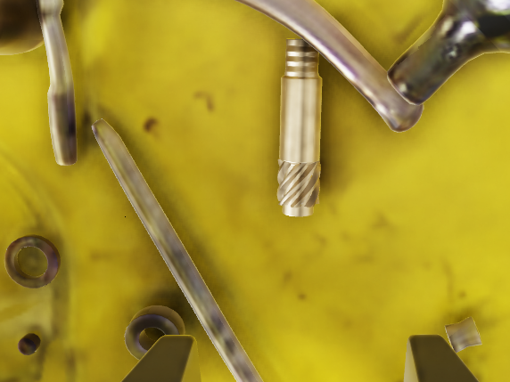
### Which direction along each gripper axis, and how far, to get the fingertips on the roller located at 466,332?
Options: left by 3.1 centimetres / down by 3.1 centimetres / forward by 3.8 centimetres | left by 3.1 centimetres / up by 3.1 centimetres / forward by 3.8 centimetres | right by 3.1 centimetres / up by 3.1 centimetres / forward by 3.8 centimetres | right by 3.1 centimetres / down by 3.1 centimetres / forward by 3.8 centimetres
right by 3.1 centimetres / down by 3.1 centimetres / forward by 3.8 centimetres

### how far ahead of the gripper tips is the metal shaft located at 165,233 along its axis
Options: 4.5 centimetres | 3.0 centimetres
4.5 centimetres

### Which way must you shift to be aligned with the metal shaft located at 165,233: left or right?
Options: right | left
left

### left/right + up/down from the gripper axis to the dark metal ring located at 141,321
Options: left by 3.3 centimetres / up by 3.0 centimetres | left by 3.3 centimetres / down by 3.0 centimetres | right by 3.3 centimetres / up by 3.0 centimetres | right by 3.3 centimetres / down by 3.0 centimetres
left by 3.3 centimetres / down by 3.0 centimetres

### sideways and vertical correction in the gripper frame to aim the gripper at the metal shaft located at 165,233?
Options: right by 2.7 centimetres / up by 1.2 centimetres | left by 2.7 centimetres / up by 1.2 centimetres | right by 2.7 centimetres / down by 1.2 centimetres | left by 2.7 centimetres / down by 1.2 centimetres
left by 2.7 centimetres / down by 1.2 centimetres

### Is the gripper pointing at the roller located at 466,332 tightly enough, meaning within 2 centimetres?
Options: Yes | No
No

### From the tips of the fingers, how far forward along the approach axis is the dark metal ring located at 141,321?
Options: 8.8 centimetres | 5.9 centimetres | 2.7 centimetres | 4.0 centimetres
4.0 centimetres

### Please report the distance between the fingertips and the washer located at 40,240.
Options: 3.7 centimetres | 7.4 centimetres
7.4 centimetres

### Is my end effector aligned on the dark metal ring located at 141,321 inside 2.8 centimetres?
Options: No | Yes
No

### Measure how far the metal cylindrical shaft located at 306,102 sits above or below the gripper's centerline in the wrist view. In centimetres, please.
up by 1.3 centimetres

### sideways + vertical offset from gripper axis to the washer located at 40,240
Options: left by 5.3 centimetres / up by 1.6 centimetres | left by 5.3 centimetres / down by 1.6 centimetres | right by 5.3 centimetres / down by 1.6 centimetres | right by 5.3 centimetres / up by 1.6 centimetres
left by 5.3 centimetres / down by 1.6 centimetres

